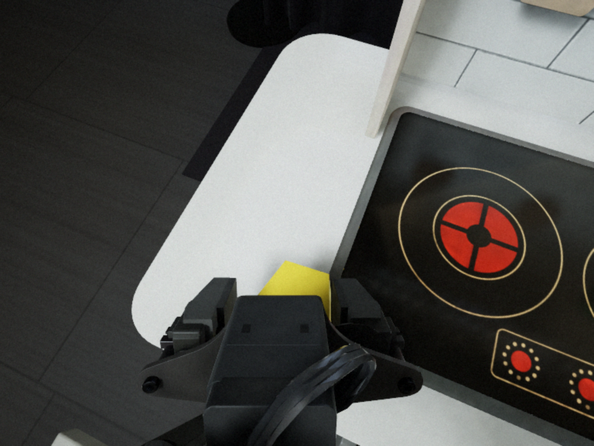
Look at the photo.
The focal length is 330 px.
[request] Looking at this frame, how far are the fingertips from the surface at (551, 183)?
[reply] ~210 millimeters
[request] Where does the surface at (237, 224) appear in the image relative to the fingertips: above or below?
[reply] Above
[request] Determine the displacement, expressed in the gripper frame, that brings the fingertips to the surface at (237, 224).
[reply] Left by 35 millimeters, up by 20 millimeters and forward by 61 millimeters
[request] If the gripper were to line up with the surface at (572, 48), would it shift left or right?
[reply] Right
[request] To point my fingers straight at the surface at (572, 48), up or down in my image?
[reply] Up
